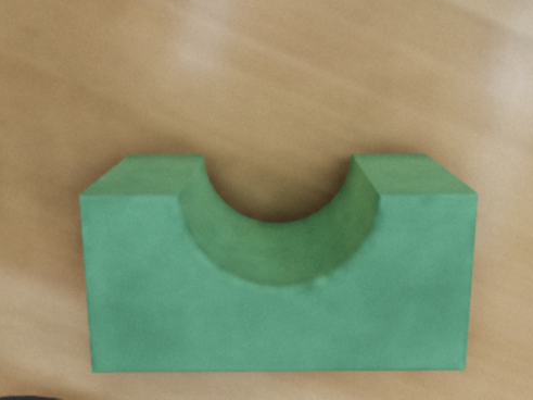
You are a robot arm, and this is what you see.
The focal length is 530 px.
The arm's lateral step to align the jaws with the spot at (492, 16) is 51 mm to the right.
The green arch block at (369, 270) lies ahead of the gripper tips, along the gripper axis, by 8 mm.
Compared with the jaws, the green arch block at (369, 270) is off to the right.
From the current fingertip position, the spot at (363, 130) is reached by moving 21 mm to the right, 36 mm up and 41 mm forward.
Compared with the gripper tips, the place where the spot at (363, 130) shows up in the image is higher.
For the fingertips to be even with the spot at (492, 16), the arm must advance 37 mm.
